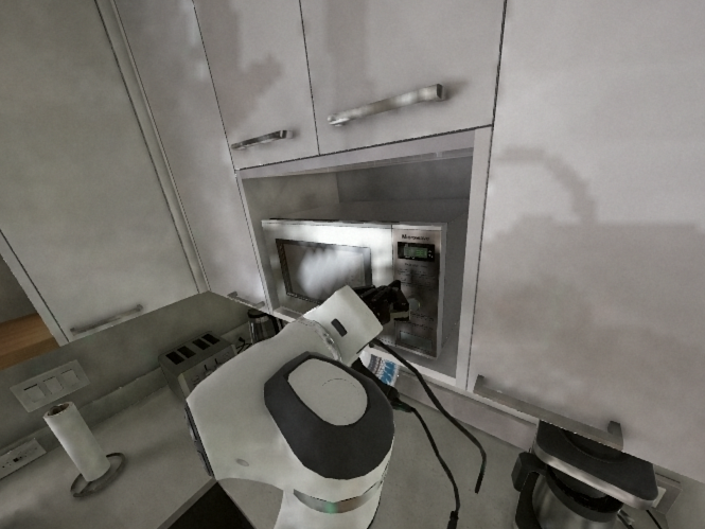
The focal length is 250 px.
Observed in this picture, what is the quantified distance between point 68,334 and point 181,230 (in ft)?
1.46

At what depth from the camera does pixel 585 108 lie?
268 millimetres

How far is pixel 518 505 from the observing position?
625 mm

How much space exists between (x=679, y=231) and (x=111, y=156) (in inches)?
47.61

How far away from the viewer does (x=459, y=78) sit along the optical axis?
325mm

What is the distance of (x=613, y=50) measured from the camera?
0.25 m

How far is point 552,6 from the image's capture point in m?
0.26

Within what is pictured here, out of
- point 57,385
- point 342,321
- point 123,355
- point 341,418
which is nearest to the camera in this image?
point 341,418

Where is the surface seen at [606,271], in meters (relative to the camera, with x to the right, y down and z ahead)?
(0.290, 0.012, 0.291)

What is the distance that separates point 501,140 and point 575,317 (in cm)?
24.0

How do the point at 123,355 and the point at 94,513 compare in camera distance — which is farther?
the point at 123,355

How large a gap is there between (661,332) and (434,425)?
81.7cm

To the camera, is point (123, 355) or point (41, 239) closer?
point (41, 239)

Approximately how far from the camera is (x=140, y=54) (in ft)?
2.49

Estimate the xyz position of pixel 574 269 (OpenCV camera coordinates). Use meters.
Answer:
(0.268, 0.010, 0.308)

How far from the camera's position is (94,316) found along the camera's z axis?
78.3 centimetres

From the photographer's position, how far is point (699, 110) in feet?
0.75
